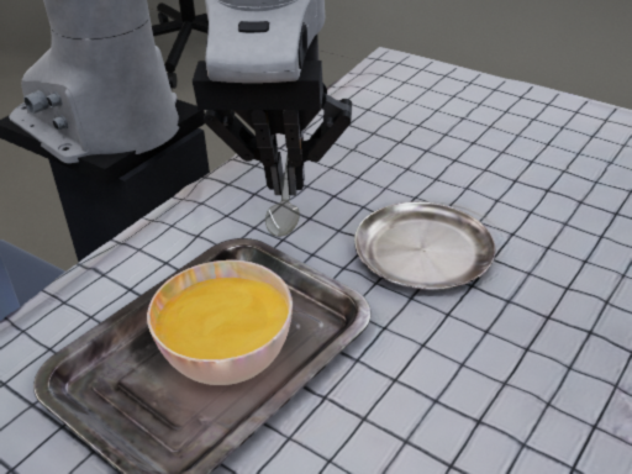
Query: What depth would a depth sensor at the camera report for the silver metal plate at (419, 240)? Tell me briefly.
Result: The camera sees the silver metal plate at (419, 240) at a depth of 75.8 cm.
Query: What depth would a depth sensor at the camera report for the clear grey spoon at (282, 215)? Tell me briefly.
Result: The camera sees the clear grey spoon at (282, 215) at a depth of 68.0 cm.
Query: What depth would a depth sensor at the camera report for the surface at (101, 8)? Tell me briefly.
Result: The camera sees the surface at (101, 8) at a depth of 78.5 cm.
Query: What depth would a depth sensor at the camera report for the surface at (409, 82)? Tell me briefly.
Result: The camera sees the surface at (409, 82) at a depth of 104.3 cm.
